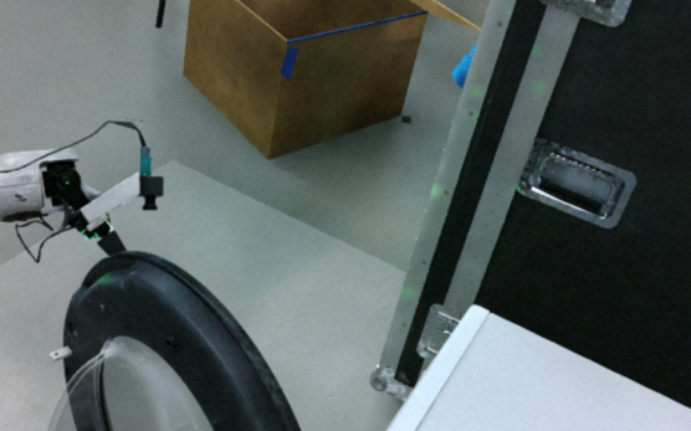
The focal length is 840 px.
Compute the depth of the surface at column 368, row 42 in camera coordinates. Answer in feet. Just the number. 8.1
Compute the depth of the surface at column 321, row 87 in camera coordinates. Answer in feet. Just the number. 8.0
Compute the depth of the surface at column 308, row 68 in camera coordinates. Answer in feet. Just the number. 7.7
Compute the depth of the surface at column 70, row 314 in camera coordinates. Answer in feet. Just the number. 3.4
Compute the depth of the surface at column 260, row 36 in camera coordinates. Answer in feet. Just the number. 7.6
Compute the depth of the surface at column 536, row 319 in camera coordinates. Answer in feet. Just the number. 4.5
